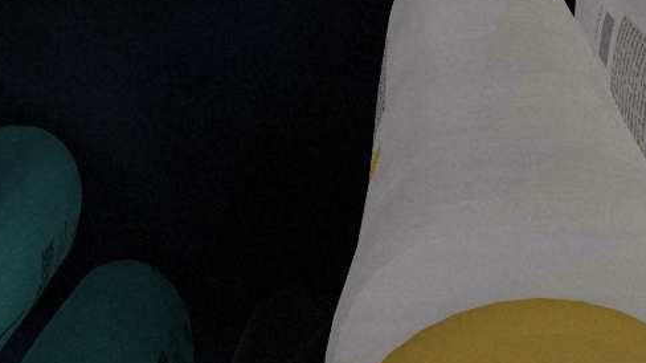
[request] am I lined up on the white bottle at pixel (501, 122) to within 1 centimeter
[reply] no
